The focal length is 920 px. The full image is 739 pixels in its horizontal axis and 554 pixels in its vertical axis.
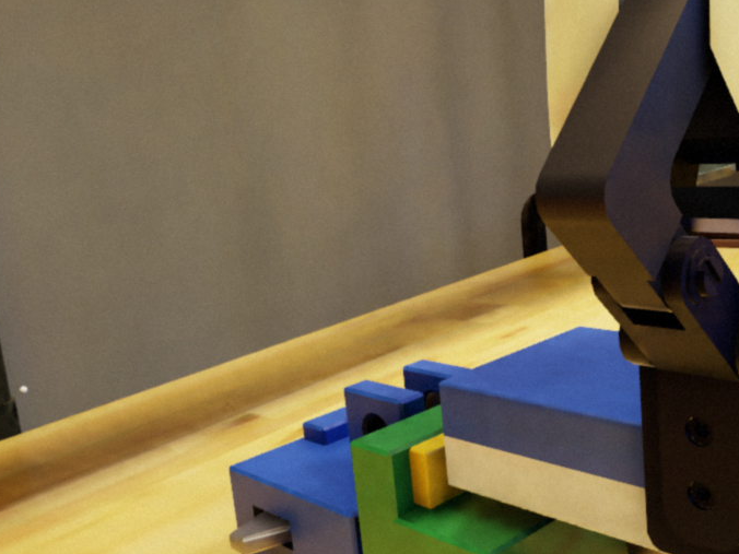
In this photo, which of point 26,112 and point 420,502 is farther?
point 26,112

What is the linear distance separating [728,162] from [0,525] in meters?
0.299

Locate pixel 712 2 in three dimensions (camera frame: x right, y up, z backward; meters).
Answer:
(0.050, 0.040, -0.134)

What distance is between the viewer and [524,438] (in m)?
0.208

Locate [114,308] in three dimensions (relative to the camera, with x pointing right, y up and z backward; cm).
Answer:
(-17.8, -2.2, -65.1)

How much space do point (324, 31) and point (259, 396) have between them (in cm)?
40.6

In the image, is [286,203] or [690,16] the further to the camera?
[286,203]

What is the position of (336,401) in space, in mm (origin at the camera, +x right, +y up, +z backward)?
(-16, -62, -453)

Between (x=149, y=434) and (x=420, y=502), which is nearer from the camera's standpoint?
(x=420, y=502)

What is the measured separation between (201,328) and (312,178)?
0.538 ft

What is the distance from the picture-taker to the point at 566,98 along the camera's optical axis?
0.157 meters

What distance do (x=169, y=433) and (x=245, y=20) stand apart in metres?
0.396

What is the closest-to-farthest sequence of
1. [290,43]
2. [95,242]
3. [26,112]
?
[26,112]
[95,242]
[290,43]

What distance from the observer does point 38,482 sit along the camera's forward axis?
15.32 inches

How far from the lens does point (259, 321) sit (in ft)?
2.441

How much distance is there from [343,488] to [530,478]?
0.074 m

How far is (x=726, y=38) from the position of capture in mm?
134

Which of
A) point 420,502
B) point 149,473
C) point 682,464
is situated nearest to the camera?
point 682,464

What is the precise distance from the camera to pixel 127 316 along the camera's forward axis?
0.658 metres

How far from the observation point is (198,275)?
2.294 feet

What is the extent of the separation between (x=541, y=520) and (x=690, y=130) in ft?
0.354

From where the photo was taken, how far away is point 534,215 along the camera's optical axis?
861mm

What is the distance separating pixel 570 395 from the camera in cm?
20.6
